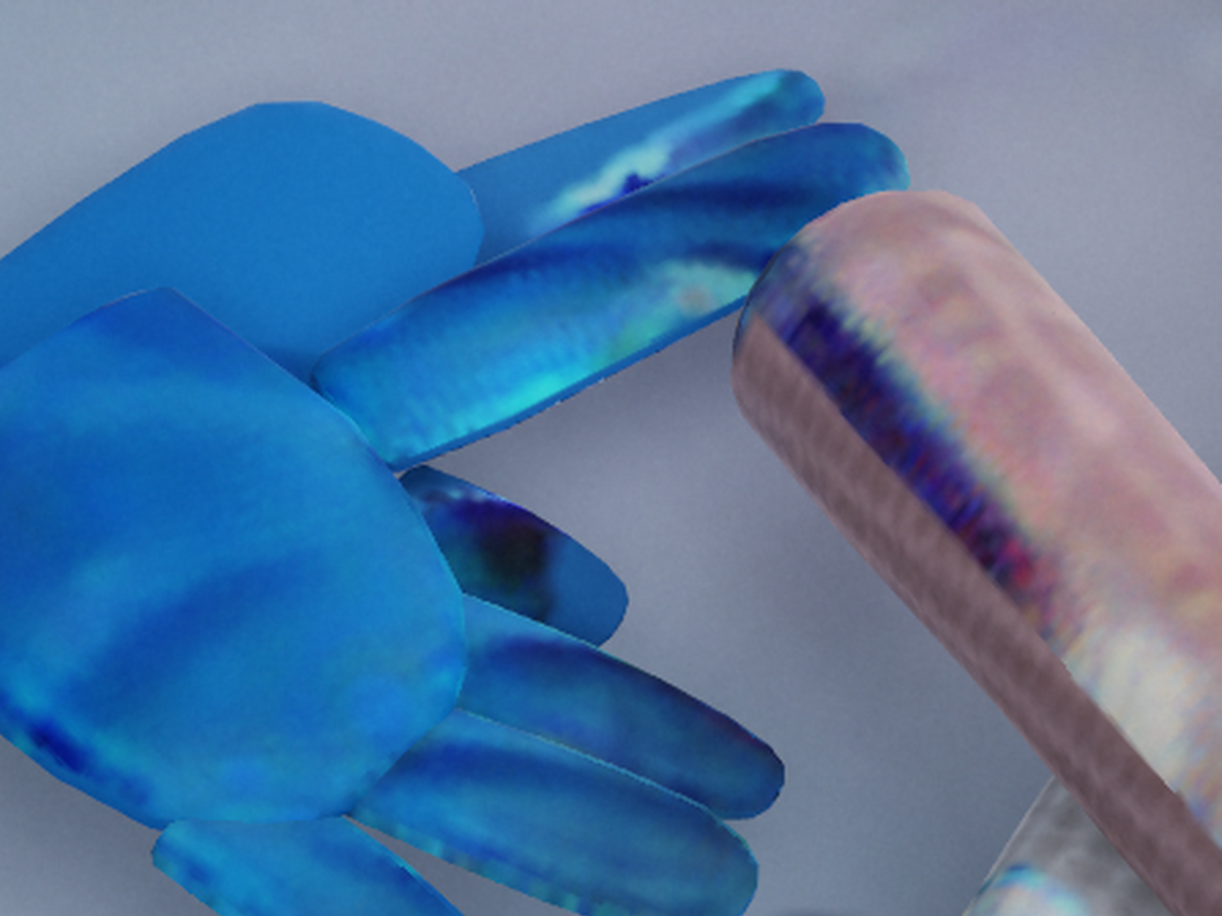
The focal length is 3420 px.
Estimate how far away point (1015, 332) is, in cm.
49.2
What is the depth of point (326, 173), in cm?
59.0
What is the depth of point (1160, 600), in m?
0.456
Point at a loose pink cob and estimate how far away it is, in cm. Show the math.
Pixel: (947, 493)
Opposite edges: (949, 653), (1188, 445)
Size in pixels = sqrt((1188 - 949)**2 + (653 - 445)**2) = 317 px
True size ~ 4.4 cm
Distance from the camera = focal length * true size / size in pixels = 3420 * 4.4 / 317 = 47.5 cm
